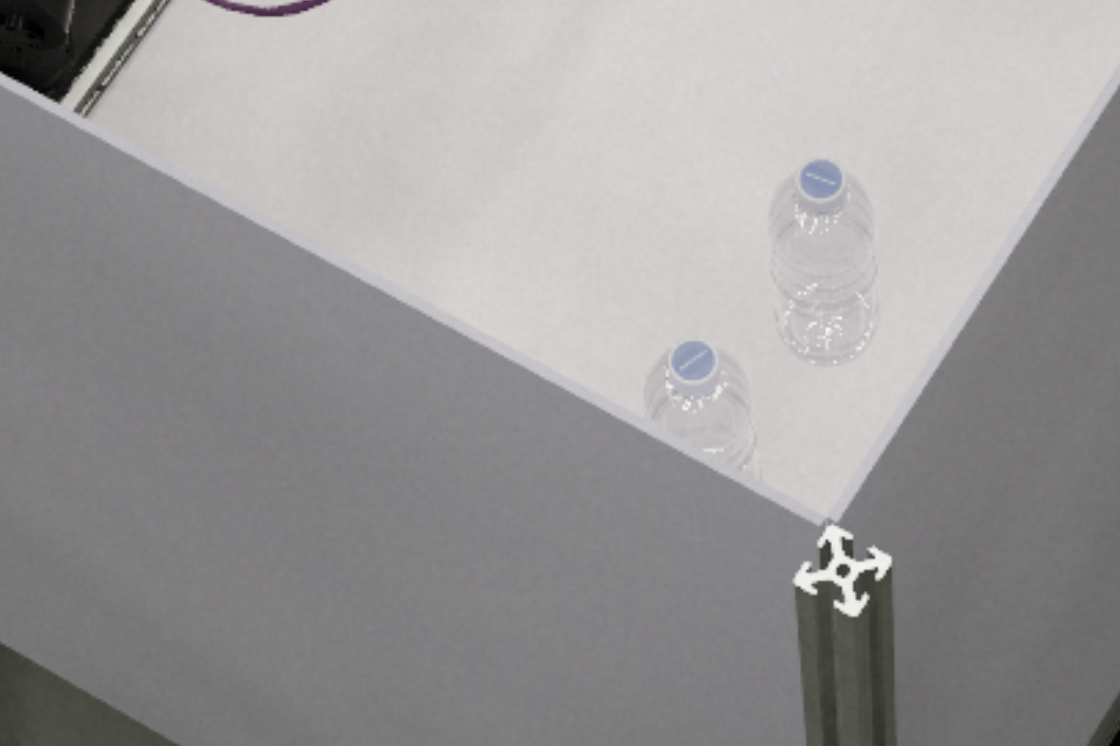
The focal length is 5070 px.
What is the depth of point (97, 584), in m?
2.882
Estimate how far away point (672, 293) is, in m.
3.143
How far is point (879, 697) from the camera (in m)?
2.198
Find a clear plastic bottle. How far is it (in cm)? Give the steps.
Location: (804, 265)
Edges: (770, 269), (877, 266)
Span in pixels = √((877 − 770)² + (269 − 266)²) = 107 px
Physical span ≈ 6.3 cm
Distance = focal length × physical span ÷ span in pixels = 5070 × 6.3 ÷ 107 = 298.5 cm
